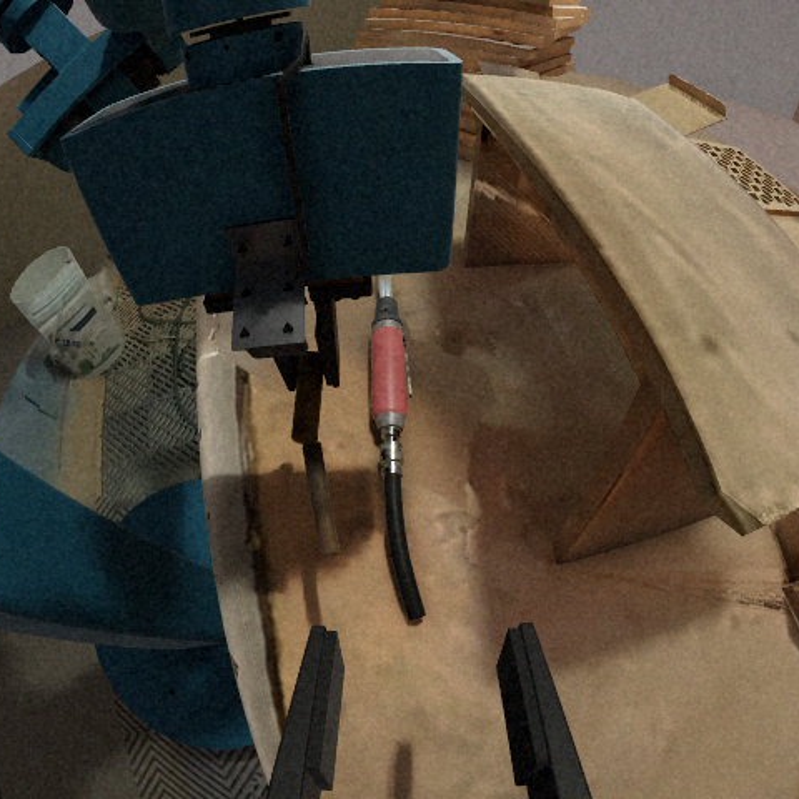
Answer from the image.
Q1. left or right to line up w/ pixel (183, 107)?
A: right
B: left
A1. B

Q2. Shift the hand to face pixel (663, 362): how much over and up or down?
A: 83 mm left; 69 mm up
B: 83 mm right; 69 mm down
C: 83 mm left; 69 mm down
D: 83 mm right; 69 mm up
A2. D

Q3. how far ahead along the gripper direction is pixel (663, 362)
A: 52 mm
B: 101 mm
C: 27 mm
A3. A

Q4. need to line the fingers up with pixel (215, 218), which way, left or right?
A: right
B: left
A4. B

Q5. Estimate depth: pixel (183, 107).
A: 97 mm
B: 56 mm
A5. A

